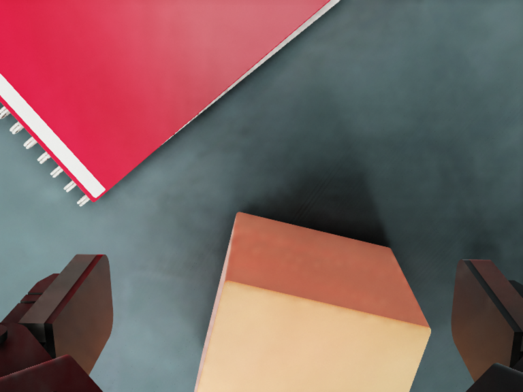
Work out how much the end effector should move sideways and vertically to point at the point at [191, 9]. Left 3.4 cm, up 6.7 cm.
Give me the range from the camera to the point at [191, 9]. ~22.2 cm.
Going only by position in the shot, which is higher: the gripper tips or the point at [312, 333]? The gripper tips.
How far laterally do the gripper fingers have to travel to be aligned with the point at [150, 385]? Left 6.0 cm.
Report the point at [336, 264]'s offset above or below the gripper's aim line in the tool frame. Down 2.3 cm.
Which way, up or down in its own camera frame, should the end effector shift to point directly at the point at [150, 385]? Down.
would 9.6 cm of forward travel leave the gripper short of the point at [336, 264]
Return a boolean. False
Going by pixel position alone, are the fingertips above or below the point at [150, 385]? Above.
